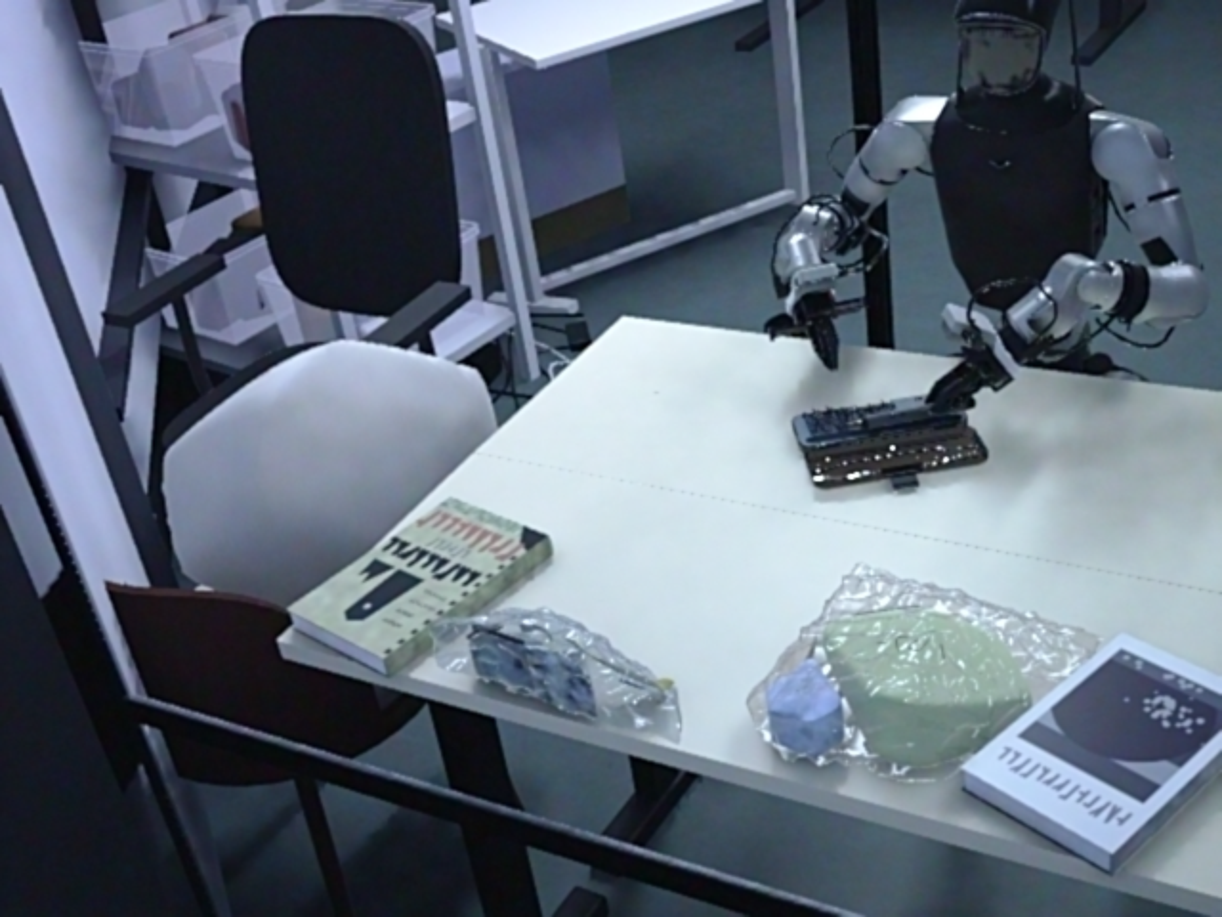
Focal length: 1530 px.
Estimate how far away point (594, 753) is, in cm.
261.3
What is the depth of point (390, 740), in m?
2.72
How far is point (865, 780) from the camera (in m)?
1.38
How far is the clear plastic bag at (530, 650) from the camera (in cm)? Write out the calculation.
Physical size: about 26.7 cm
Edges: (436, 619), (677, 700)
Size in pixels = sqrt((677 - 436)^2 + (700 - 619)^2) = 254 px
Depth = focal length * physical size / size in pixels = 1530 * 26.7 / 254 = 160.8 cm
